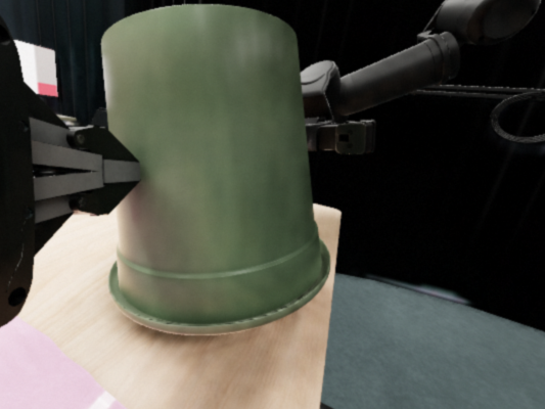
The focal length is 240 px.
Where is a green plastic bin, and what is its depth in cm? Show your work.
Pixel: (244, 143)
Edges: (211, 4), (220, 334)
Apparent size = √((220 − 211)² + (334 − 4)²) = 330 px
Actual size ≈ 19.9 cm
Distance from the camera = focal length × actual size / apparent size = 240 × 19.9 / 330 = 14.5 cm
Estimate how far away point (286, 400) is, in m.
0.153
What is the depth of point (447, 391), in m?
0.812
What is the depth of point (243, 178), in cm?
15.2
